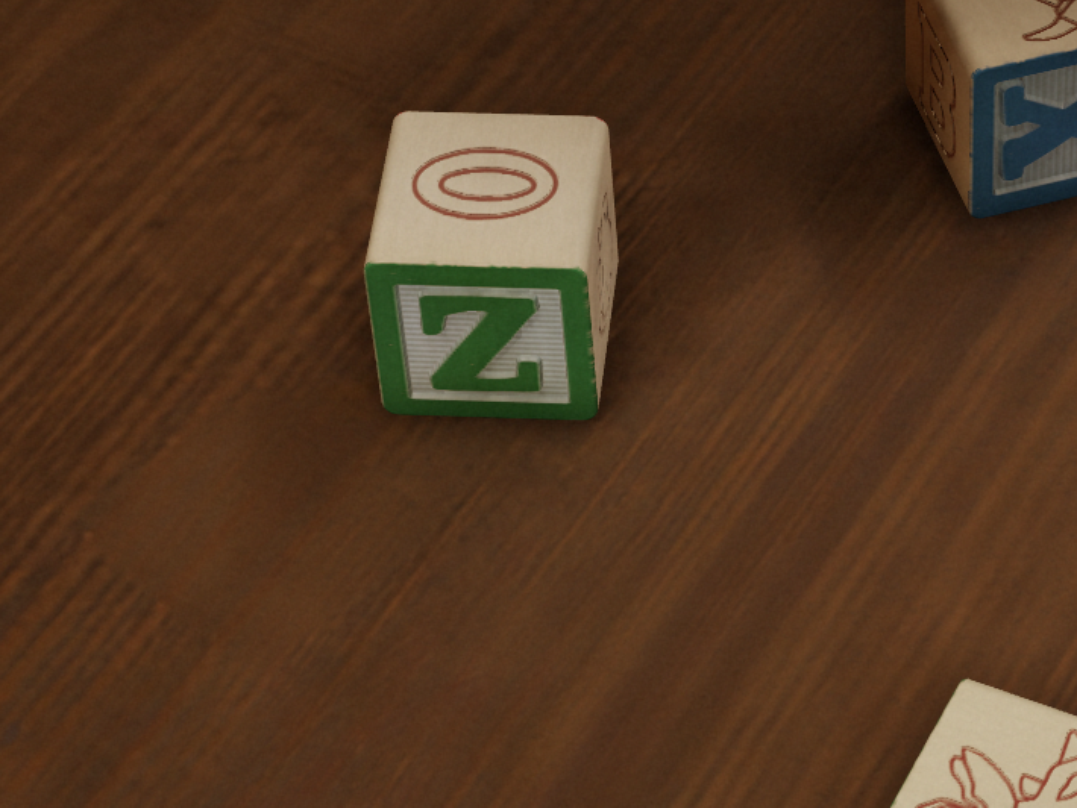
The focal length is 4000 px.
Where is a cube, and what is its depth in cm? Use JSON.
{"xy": [452, 290], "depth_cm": 53.7}
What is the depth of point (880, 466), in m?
0.545
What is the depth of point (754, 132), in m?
0.593
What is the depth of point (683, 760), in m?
0.510
